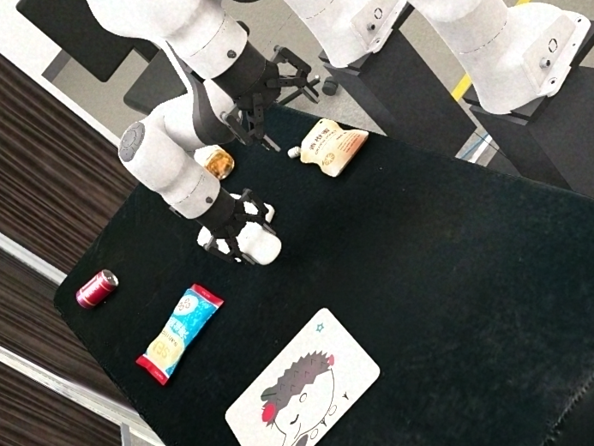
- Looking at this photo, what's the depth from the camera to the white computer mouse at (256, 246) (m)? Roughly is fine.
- 1.5 metres.
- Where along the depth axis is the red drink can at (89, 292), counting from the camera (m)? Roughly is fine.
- 1.9 metres.
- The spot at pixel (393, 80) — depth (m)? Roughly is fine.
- 1.8 metres.
